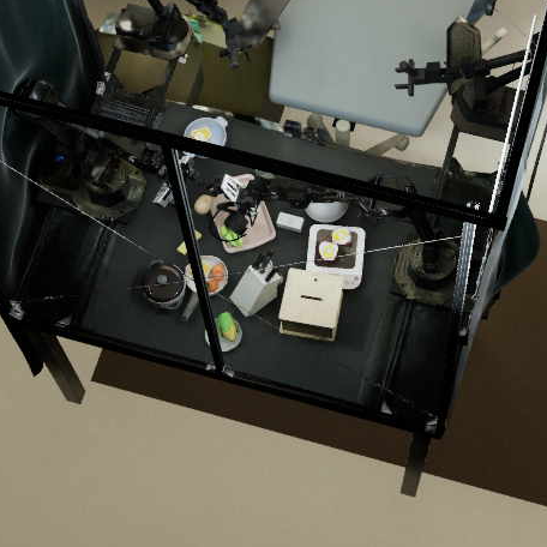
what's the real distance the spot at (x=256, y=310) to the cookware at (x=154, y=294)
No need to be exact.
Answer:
0.3 m
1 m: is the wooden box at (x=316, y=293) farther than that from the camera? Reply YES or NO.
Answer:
YES
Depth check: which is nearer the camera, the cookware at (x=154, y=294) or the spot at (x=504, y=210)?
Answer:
the spot at (x=504, y=210)
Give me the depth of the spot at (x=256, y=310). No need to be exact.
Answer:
3.6 m
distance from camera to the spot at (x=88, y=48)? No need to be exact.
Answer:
3.7 m
